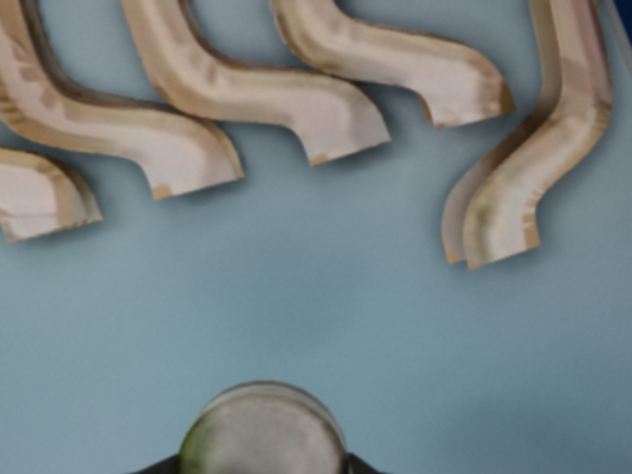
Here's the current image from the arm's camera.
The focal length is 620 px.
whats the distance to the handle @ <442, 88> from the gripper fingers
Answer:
Right now, the handle @ <442, 88> is 0.167 metres from the gripper tips.
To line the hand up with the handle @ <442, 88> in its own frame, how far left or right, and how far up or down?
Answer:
The sideways and vertical offset from the gripper's axis to the handle @ <442, 88> is 0.070 metres to the right and 0.129 metres up.
